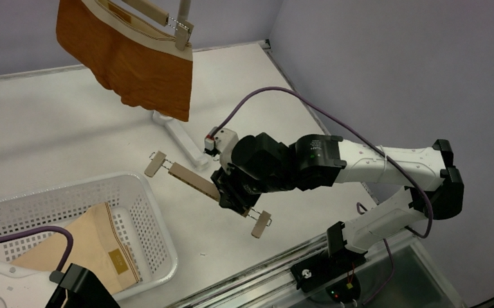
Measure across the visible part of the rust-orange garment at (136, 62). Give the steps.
True size ≈ 34.2 cm
Opposite edges: (56, 20), (191, 91)
Size in pixels = √((191 − 56)² + (91 − 20)²) = 153 px
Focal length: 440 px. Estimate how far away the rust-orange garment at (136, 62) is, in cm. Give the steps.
Depth = focal length × true size / size in pixels = 440 × 34.2 / 153 = 98.4 cm
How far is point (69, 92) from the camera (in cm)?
116.7
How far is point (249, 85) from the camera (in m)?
1.381
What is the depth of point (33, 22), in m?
1.080
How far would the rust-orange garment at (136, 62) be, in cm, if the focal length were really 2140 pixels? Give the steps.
Depth = focal length × true size / size in pixels = 2140 × 34.2 / 153 = 478.4 cm
